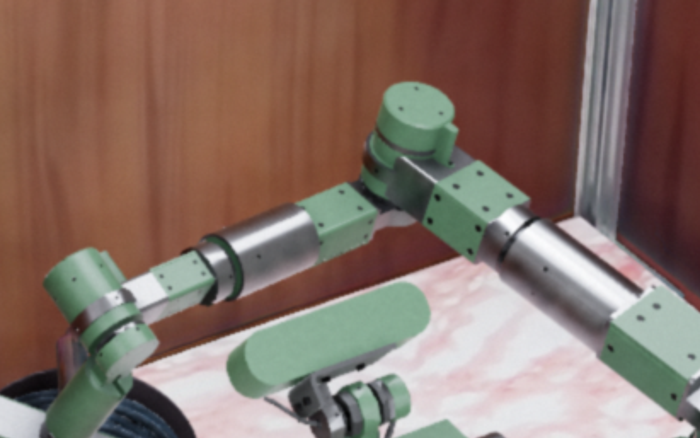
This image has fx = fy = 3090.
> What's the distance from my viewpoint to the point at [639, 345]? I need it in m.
The depth is 2.52 m.
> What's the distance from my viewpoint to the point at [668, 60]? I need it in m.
The depth is 3.35 m.
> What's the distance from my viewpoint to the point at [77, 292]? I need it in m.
The depth is 2.48 m.
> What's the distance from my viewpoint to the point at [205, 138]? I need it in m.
The depth is 3.18 m.
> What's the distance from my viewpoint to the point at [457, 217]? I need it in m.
The depth is 2.62 m.
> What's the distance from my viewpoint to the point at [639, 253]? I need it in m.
The depth is 3.51 m.
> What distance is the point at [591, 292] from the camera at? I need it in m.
The point at [591, 292] sits about 2.56 m away.
